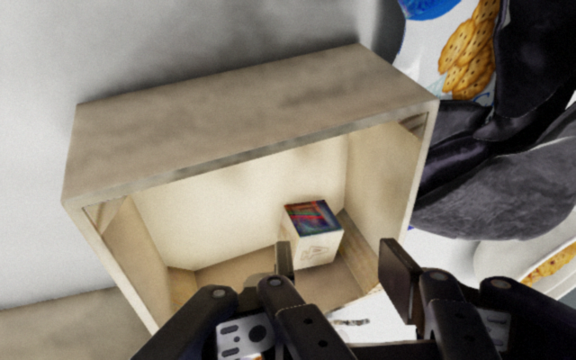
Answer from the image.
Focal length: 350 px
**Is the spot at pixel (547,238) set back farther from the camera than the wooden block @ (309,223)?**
yes

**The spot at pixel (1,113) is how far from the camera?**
about 14 cm

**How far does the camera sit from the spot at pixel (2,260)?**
about 18 cm

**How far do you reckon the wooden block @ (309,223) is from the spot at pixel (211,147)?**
about 11 cm

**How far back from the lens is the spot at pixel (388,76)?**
about 15 cm

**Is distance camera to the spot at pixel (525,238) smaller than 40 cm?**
yes

